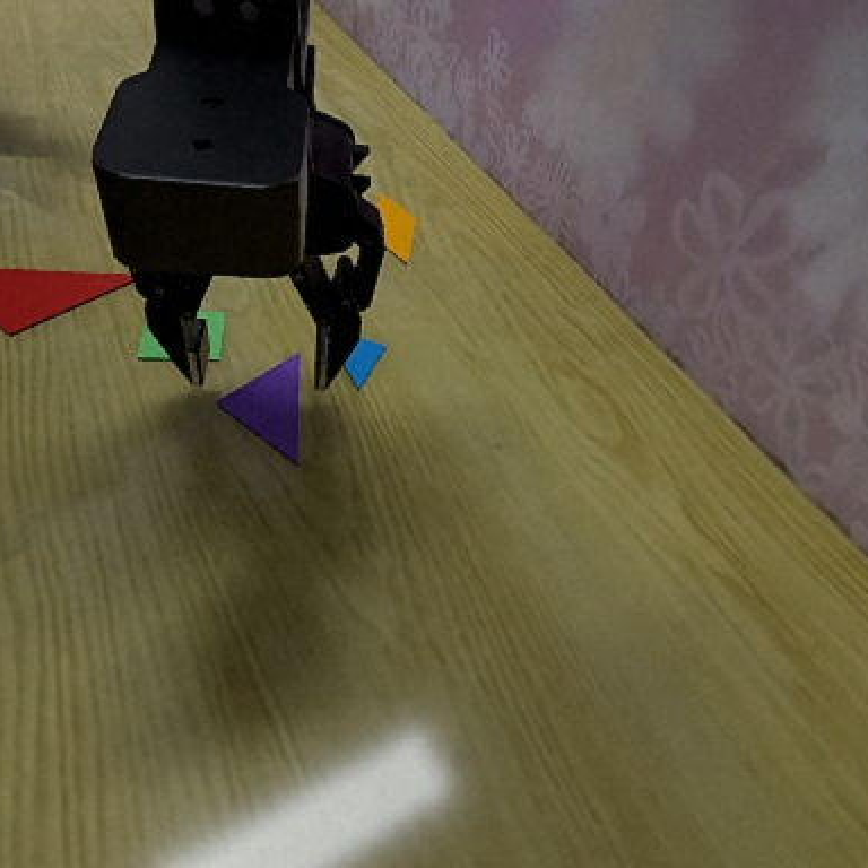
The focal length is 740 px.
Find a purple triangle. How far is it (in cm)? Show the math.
Pixel: (276, 419)
Edges: (219, 407), (298, 409)
Size in the image = sqrt((298 - 219)^2 + (409 - 407)^2) = 79 px
Actual size: about 4.0 cm
Distance from the camera = focal length * actual size / size in the image = 740 * 4.0 / 79 = 37.5 cm
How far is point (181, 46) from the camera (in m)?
0.205
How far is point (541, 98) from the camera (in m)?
0.536
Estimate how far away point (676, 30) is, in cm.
42.4
